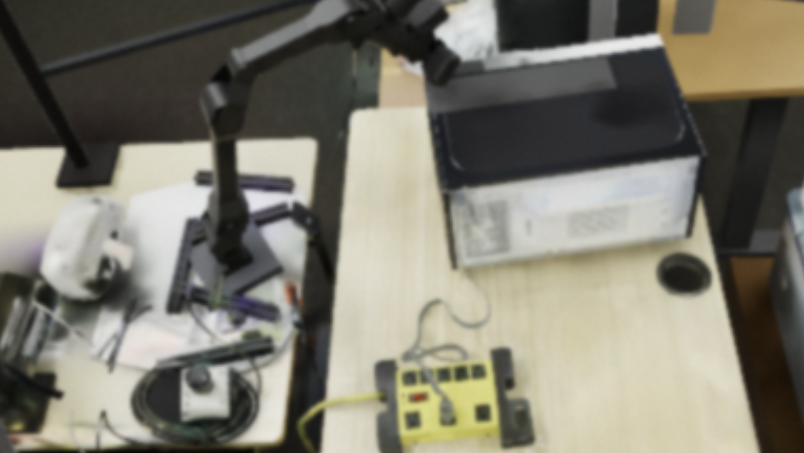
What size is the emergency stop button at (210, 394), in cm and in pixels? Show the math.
True span: about 9.4 cm
Edges: (181, 394), (235, 394)
Apparent span = 235 - 181 = 54 px
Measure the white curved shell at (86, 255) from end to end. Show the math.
True span: about 19.5 cm
Edges: (76, 299), (102, 195)
Apparent span = sqrt((102 - 76)^2 + (299 - 195)^2) = 107 px
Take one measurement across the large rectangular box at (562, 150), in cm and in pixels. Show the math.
True span: about 44.0 cm
Edges: (435, 169), (698, 132)
Apparent span = sqrt((698 - 435)^2 + (169 - 132)^2) = 266 px
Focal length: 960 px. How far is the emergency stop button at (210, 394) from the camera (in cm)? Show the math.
Depth = focal length * true span / apparent span = 960 * 9.4 / 54 = 167.1 cm
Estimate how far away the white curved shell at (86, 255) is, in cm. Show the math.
Depth = focal length * true span / apparent span = 960 * 19.5 / 107 = 175.0 cm
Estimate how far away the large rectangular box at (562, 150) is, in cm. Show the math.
Depth = focal length * true span / apparent span = 960 * 44.0 / 266 = 158.8 cm
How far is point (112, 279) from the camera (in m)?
1.83
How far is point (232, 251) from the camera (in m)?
1.75
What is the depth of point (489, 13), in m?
2.33
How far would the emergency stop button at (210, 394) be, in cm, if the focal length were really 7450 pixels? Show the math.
Depth = focal length * true span / apparent span = 7450 * 9.4 / 54 = 1296.9 cm
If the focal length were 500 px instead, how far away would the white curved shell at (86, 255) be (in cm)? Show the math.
Depth = focal length * true span / apparent span = 500 * 19.5 / 107 = 91.1 cm
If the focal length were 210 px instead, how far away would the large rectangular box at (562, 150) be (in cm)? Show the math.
Depth = focal length * true span / apparent span = 210 * 44.0 / 266 = 34.7 cm
